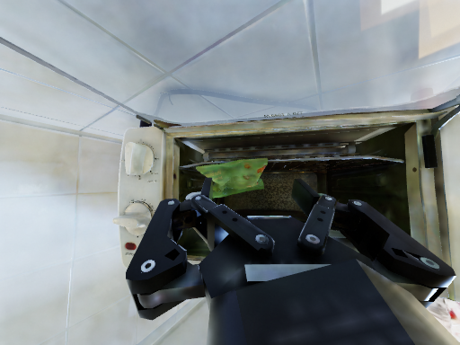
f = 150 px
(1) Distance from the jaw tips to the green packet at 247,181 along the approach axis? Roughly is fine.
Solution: ~2 centimeters
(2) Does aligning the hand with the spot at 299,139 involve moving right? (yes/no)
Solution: Yes
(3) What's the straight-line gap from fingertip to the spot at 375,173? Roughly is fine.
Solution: ~18 centimeters
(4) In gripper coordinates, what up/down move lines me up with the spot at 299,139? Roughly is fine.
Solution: Up: 3 centimeters
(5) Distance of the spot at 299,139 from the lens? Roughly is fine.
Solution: ~24 centimeters
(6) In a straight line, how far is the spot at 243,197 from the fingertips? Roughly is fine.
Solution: ~23 centimeters
